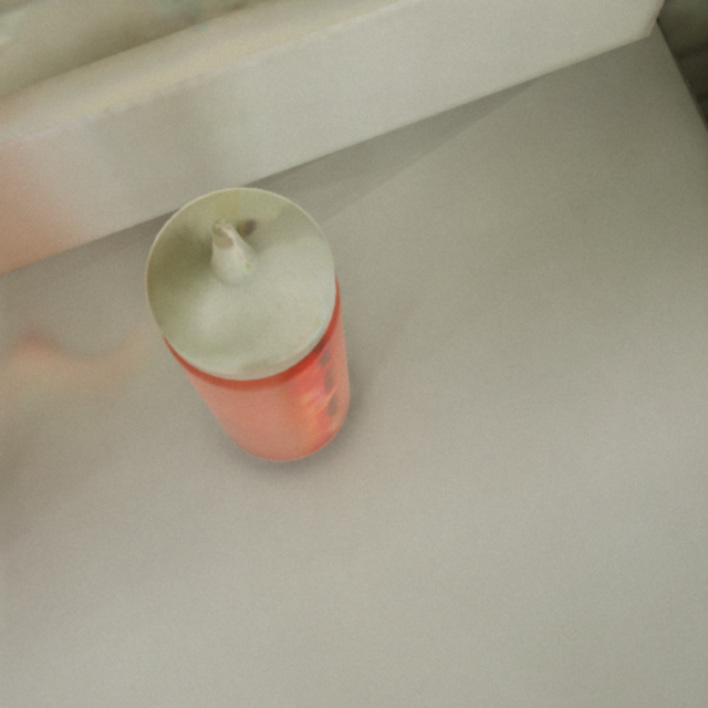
the depth at point (513, 467), in millimetres?
Answer:
475 millimetres
How far apart, point to point, are point (513, 467) and point (118, 547), in millimetres?
Answer:
150 millimetres
What depth would a depth sensor at the camera report for point (50, 638), in millimetres?
Answer:
463 millimetres
How far is point (146, 560) from where the picture was taken, in millimetres?
Answer:
469 millimetres
